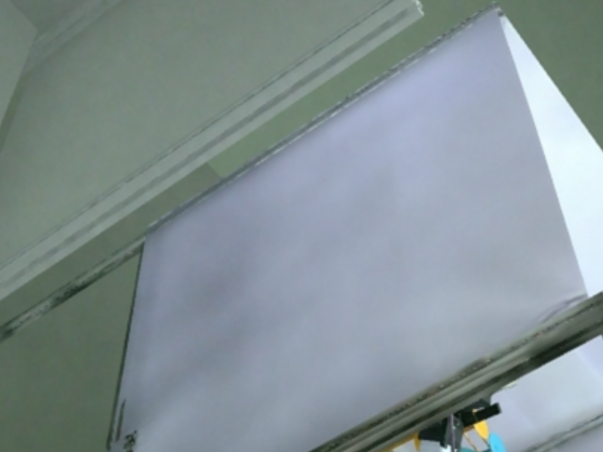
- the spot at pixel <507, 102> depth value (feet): 8
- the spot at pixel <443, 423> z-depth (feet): 7
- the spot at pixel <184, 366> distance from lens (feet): 8
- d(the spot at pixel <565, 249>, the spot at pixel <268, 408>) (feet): 2
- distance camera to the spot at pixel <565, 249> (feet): 6
